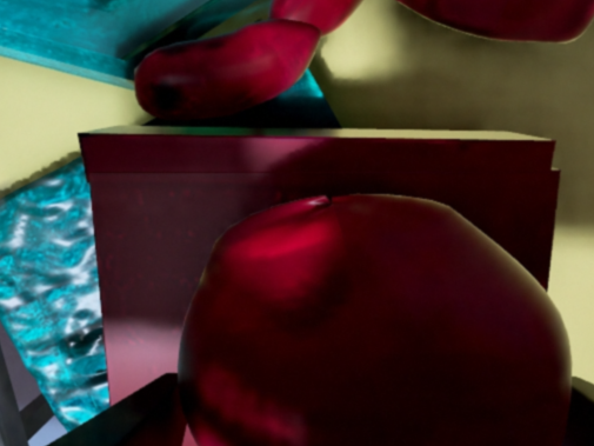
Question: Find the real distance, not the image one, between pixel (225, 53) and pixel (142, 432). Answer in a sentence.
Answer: Measured in 3D, the distance from pixel (225, 53) to pixel (142, 432) is 8.3 centimetres.

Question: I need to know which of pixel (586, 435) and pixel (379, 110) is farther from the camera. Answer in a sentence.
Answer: Ranking pixel (586, 435) and pixel (379, 110) by depth, the farther comes out as pixel (379, 110).

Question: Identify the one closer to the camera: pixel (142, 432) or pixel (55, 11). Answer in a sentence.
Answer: Between pixel (142, 432) and pixel (55, 11), the lens is nearest to pixel (142, 432).

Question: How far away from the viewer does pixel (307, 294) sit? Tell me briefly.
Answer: In camera coordinates, pixel (307, 294) has a depth of 8.1 centimetres.

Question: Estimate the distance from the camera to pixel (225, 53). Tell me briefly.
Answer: The camera's distance to pixel (225, 53) comes out to 12.1 centimetres.

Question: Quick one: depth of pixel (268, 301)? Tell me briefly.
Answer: The scene depth at pixel (268, 301) is 8.3 centimetres.

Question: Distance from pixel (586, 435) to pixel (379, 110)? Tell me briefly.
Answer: The distance of pixel (379, 110) from pixel (586, 435) is about 10.7 centimetres.

